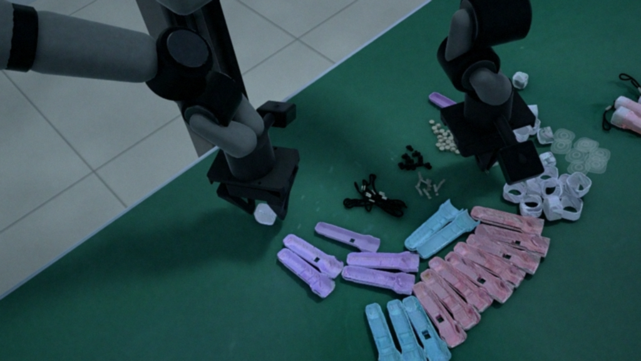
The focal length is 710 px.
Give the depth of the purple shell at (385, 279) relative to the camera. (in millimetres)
867 mm
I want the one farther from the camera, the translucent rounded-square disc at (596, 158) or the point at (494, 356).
the translucent rounded-square disc at (596, 158)
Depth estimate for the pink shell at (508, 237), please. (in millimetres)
884 mm
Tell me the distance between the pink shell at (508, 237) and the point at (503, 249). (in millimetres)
21 mm
